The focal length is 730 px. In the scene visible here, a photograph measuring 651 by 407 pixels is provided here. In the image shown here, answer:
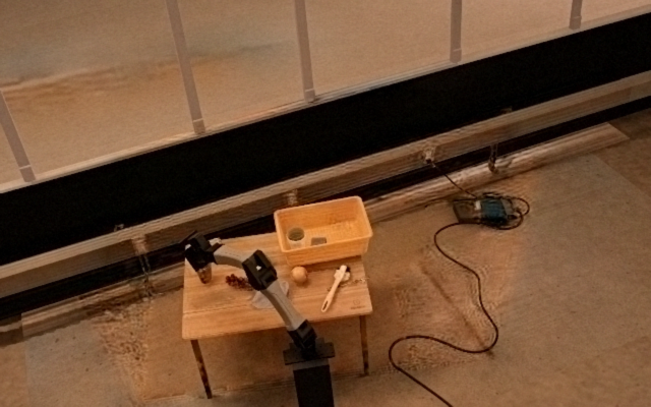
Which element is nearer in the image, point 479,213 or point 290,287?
point 290,287

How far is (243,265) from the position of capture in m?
2.690

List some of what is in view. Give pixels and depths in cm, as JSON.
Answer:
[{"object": "white dish brush", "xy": [344, 273], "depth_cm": 313.7}, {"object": "battery charger", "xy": [471, 216], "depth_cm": 402.1}, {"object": "orange yellow bin", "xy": [349, 241], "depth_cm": 315.5}]

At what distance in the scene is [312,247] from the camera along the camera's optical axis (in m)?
3.139

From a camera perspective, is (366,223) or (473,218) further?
(473,218)

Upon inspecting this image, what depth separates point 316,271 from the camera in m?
3.203

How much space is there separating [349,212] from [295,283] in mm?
474

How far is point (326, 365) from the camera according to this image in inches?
110.01

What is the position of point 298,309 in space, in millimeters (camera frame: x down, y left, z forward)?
(441, 112, 3029)

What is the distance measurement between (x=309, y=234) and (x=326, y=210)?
13.6 centimetres

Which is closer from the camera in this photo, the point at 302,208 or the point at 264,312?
the point at 264,312

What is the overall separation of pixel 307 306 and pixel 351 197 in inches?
23.91

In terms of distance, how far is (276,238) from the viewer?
11.154 feet

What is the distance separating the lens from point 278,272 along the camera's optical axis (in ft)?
10.560

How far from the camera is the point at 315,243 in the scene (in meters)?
3.306

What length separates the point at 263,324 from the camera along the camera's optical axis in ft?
9.784

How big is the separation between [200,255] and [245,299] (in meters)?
0.322

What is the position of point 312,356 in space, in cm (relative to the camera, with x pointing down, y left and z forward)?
(59.0, 4.9, 281.3)
